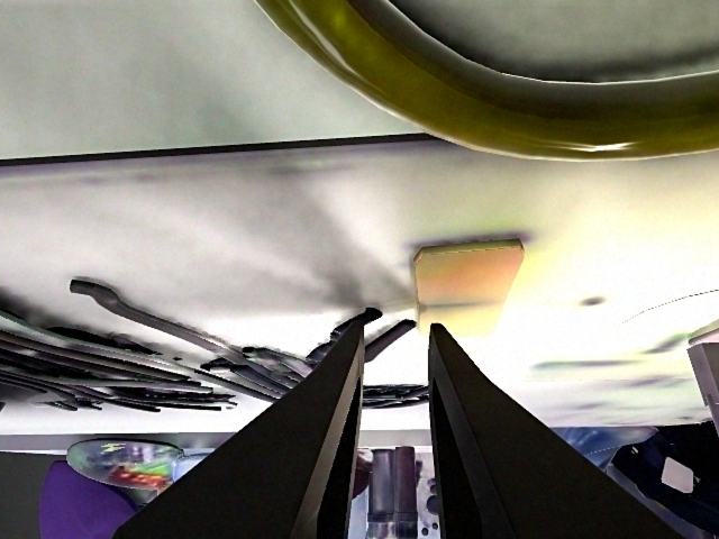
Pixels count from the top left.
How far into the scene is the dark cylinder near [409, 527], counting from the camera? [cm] 64.2 cm
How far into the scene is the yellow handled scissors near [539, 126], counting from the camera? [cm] 4.4 cm
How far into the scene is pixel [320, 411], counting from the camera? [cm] 6.8 cm
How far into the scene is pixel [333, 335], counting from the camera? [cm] 13.6 cm
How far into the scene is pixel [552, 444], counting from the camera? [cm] 5.9 cm
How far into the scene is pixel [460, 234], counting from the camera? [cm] 8.1 cm
